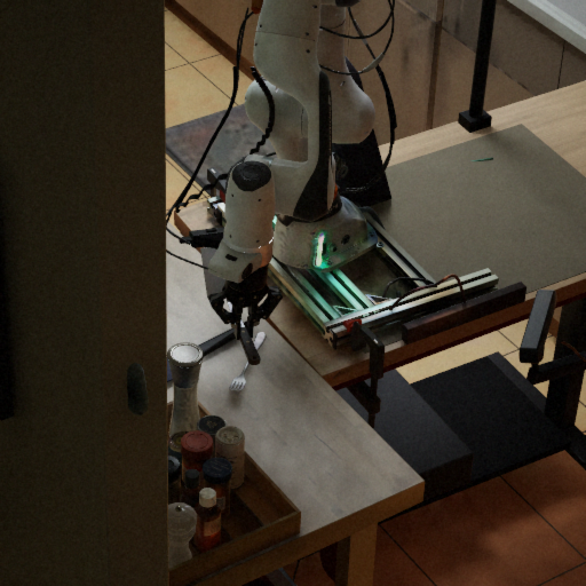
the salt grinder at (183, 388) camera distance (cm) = 320
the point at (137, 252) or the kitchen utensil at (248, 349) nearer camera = point at (137, 252)
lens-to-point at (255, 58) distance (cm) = 316
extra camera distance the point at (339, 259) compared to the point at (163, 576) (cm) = 73
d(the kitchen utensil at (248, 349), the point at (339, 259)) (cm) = 47
